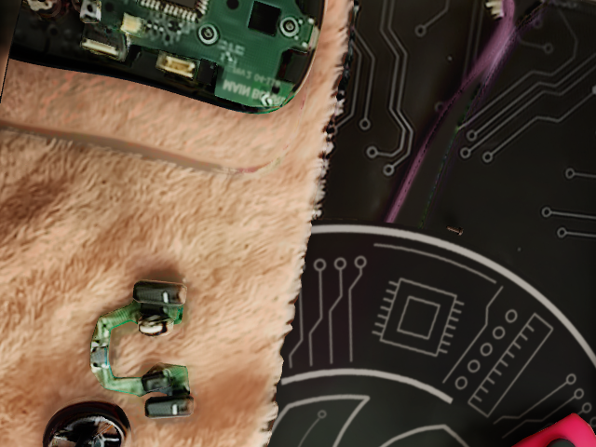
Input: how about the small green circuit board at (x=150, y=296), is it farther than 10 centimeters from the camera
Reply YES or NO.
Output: YES.
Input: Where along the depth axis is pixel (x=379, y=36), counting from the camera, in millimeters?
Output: Its depth is about 163 millimeters.
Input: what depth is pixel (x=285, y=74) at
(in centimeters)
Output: Approximately 15.2 centimeters.
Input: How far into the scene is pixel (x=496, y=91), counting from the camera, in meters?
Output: It's 0.172 meters away.
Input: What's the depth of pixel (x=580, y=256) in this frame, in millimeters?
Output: Pixel (x=580, y=256) sits about 185 millimeters away.
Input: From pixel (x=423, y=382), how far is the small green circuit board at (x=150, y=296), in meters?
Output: approx 0.099 meters
